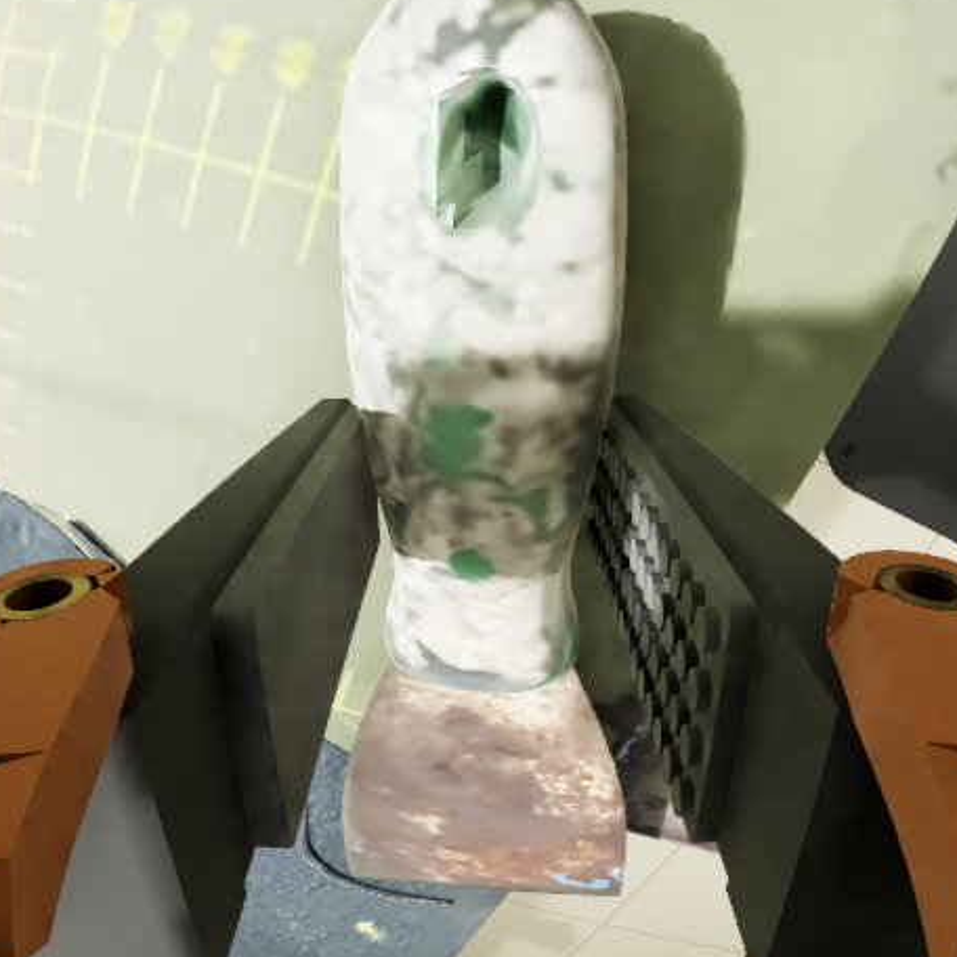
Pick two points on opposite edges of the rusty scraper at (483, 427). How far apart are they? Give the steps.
Actual size ~ 2.9 cm
Opposite edges: (365, 427), (606, 427)
Size in pixels = 606 - 365 = 241 px
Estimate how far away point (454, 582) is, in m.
0.111
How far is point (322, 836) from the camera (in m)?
0.199
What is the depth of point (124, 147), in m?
0.106
